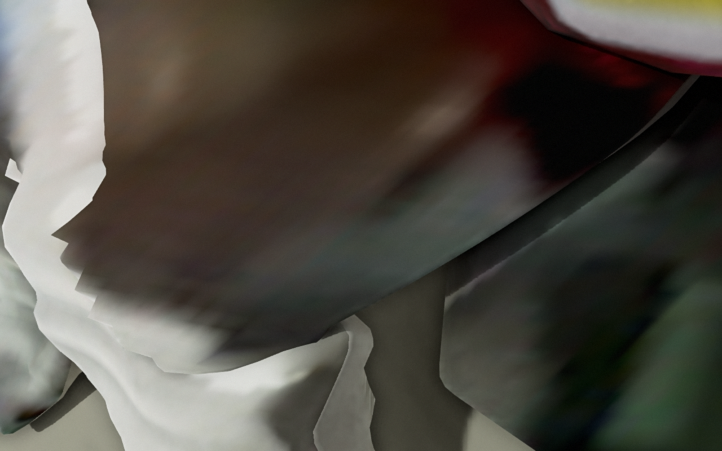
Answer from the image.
Please compute the straight-line distance between the spot at pixel 608,35 and the spot at pixel 608,105. [cm] Answer in a sentence.
The straight-line distance between the spot at pixel 608,35 and the spot at pixel 608,105 is 1.2 cm.
Please compute the straight-line distance between the spot at pixel 71,233 and the spot at pixel 230,98. [cm] Answer in a sentence.
The straight-line distance between the spot at pixel 71,233 and the spot at pixel 230,98 is 2.7 cm.
Please compute the straight-line distance between the spot at pixel 86,340 and the spot at pixel 432,213. [cm] Answer in a sentence.
The straight-line distance between the spot at pixel 86,340 and the spot at pixel 432,213 is 5.4 cm.
Where along the depth axis is the spot at pixel 432,213, counting from the camera? [cm] Answer in a sentence.
The spot at pixel 432,213 has a depth from the camera of 10.9 cm.
